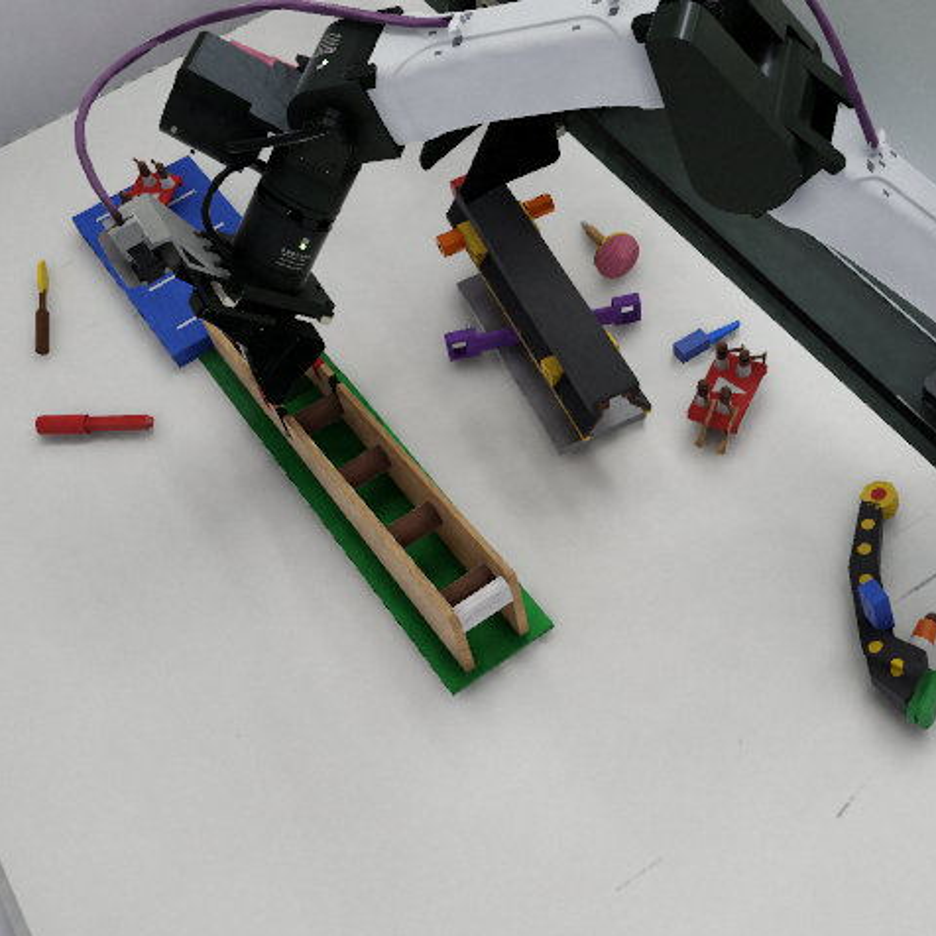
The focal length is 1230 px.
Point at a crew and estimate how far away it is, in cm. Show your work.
Position in the image: (724, 378)
Opposite edges: (698, 446), (747, 348)
Span in the image = √((747 - 698)² + (446 - 348)²) = 110 px
True span ≈ 8.1 cm
Distance from the camera = focal length × true span / span in the image = 1230 × 8.1 / 110 = 90.6 cm
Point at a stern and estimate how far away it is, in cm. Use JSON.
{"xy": [911, 679], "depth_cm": 79.2}
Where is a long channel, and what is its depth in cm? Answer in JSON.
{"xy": [529, 335], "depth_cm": 93.8}
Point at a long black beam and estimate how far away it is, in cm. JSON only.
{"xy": [524, 248], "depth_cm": 94.6}
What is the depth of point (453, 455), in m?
0.967
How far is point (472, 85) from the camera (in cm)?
70.8
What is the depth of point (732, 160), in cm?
67.7
